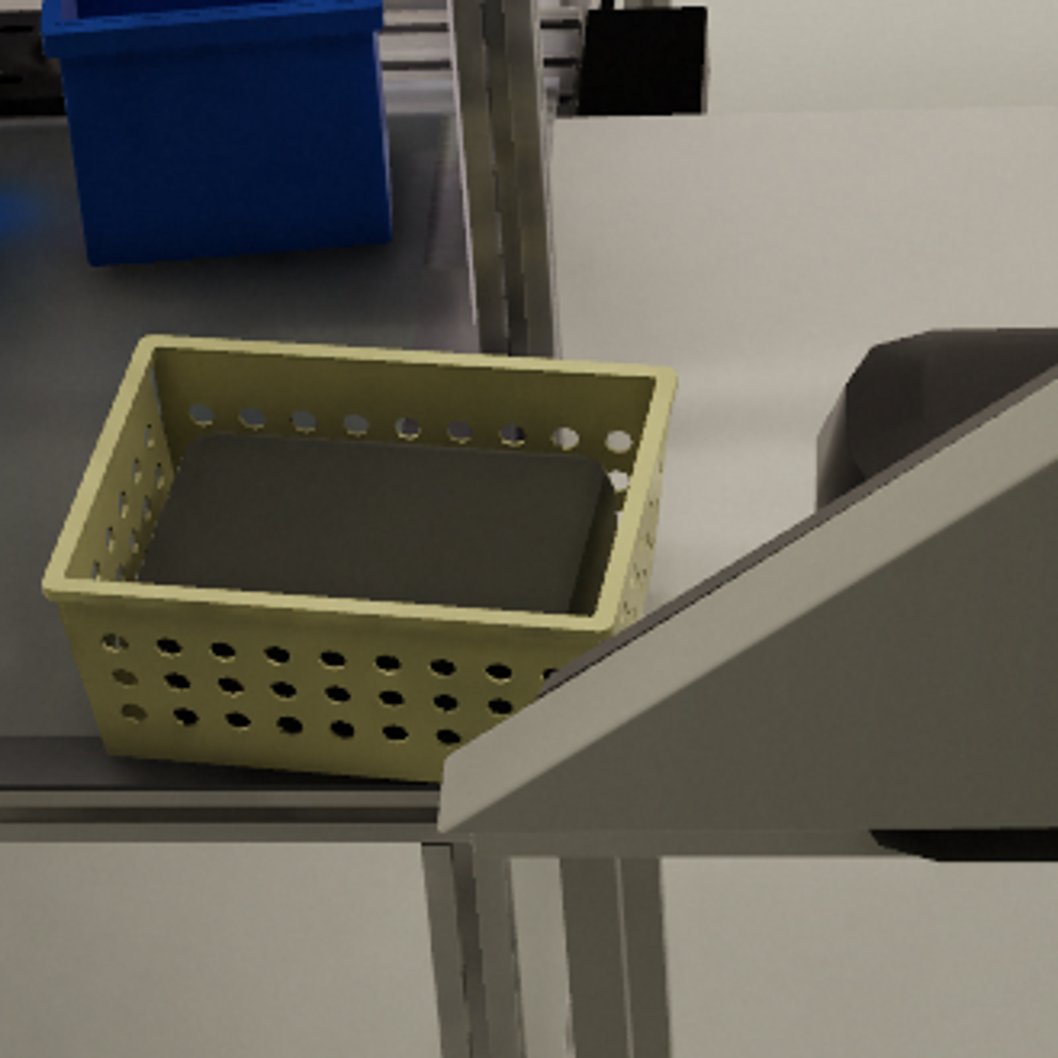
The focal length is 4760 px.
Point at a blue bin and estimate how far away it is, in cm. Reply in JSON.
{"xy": [159, 30], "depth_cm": 194.2}
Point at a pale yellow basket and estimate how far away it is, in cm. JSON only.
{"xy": [249, 625], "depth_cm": 170.9}
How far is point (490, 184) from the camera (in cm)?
181.4
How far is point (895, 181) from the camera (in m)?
2.02
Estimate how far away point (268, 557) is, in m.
1.75
